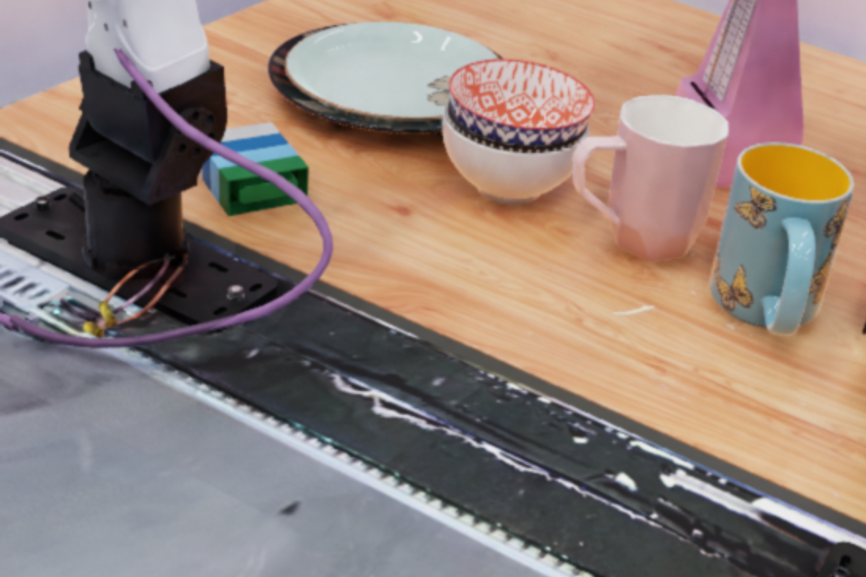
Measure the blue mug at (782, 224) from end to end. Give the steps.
True size ≈ 13.9 cm
Edges: (757, 327), (802, 146)
Size in pixels = √((802 - 757)² + (327 - 146)²) = 187 px
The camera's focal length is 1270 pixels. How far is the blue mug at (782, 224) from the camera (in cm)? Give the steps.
Depth = focal length · true size / size in pixels = 1270 · 13.9 / 187 = 94.4 cm
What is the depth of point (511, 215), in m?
1.024
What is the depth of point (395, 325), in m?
0.896
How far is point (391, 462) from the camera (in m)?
0.755
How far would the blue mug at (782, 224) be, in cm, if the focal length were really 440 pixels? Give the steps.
Depth = focal length · true size / size in pixels = 440 · 13.9 / 187 = 32.7 cm
